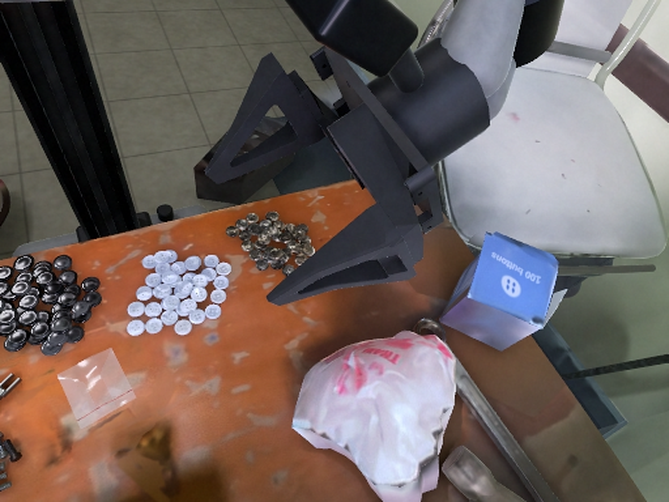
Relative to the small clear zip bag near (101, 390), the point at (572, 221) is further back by 13.9 in.
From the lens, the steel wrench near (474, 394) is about 15.4 in away.
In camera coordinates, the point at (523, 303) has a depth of 14.9 in.
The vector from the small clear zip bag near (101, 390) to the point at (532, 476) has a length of 14.2 in.
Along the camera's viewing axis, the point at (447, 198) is 27.1 in out.
